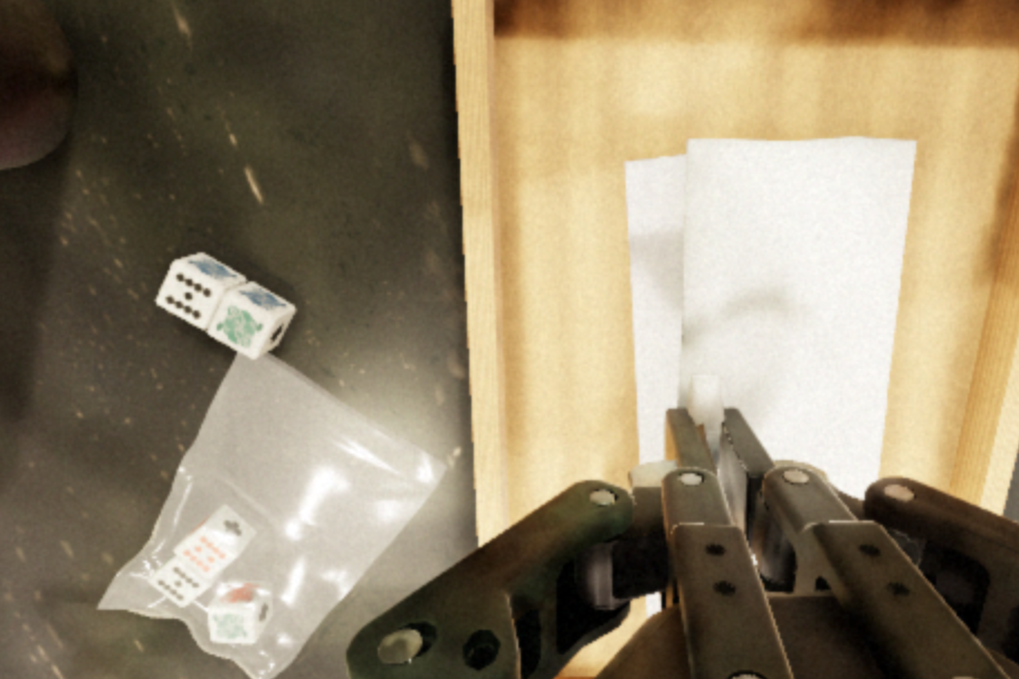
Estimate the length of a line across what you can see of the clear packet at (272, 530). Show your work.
Actual size ≈ 7.2 cm
Edge pixels: (174, 476), (359, 578)
Size in pixels = sqrt((359 - 174)^2 + (578 - 476)^2) = 211 px
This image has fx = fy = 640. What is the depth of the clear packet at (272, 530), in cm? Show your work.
Distance from the camera = focal length * actual size / size in pixels = 640 * 7.2 / 211 = 21.8 cm
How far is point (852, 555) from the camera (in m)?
0.097
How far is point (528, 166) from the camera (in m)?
0.187
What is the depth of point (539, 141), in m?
0.185
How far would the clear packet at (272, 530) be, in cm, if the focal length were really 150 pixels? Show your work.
Distance from the camera = focal length * actual size / size in pixels = 150 * 7.2 / 211 = 5.1 cm
